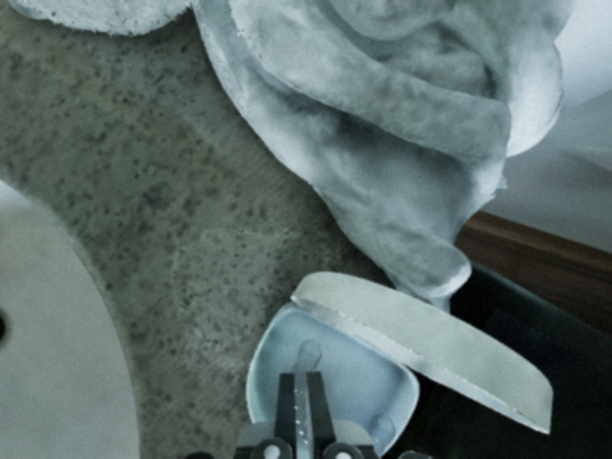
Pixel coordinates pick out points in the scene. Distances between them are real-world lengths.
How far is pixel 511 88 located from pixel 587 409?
311 mm

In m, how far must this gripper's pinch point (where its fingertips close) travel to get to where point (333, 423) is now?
0.031

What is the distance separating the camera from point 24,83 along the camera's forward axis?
12.1 centimetres

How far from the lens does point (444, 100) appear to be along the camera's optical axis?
0.305 ft

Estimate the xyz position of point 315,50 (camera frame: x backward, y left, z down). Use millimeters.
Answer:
(-79, -2, -59)

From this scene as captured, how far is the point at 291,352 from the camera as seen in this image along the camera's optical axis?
0.414 feet

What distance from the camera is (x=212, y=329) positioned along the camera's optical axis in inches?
4.98

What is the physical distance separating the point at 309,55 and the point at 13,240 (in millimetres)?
385

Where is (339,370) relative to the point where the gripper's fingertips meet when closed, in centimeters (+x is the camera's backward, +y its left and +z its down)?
(-1.7, -2.0, -0.2)

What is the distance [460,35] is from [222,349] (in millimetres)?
209

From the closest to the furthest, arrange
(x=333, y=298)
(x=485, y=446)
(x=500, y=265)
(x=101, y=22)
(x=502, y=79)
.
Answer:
(x=333, y=298), (x=101, y=22), (x=502, y=79), (x=485, y=446), (x=500, y=265)

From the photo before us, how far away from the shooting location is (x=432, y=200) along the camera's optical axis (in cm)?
12.4

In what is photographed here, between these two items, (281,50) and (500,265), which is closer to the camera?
(281,50)

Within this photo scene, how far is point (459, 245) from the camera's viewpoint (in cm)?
105.4

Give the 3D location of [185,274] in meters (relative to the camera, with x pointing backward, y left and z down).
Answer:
(-0.126, 0.067, 0.025)

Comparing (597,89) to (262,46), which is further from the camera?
(597,89)

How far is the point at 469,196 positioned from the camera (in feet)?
0.484

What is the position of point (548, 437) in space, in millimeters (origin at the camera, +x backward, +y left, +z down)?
(-238, -226, 196)

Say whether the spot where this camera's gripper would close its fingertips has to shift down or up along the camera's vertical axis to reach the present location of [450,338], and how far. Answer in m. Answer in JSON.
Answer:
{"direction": "up", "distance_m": 0.053}

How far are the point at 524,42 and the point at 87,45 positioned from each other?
0.217m

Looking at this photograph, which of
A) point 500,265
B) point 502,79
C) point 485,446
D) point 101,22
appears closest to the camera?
point 101,22

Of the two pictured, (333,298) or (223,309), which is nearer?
(333,298)

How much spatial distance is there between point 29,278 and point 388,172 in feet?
1.323

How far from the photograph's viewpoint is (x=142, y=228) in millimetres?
124

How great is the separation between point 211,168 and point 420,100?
10.2 centimetres

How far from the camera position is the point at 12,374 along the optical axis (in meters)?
0.259

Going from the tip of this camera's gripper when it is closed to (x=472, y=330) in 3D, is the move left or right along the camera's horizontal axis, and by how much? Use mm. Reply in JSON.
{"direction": "right", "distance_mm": 41}
